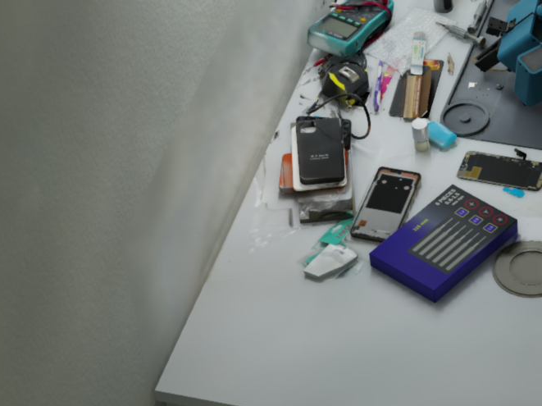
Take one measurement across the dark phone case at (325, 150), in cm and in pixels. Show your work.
Physical span ≈ 7.8 cm
Opposite edges: (297, 153), (343, 149)
Apparent span = sqrt((343 - 297)^2 + (153 - 149)^2) = 46 px
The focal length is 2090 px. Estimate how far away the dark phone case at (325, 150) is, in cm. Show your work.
Depth = focal length * physical span / apparent span = 2090 * 7.8 / 46 = 354.4 cm
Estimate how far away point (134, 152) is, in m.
3.061
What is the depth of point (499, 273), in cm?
335.3
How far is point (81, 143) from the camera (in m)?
2.861
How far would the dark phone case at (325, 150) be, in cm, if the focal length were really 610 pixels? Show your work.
Depth = focal length * physical span / apparent span = 610 * 7.8 / 46 = 103.4 cm
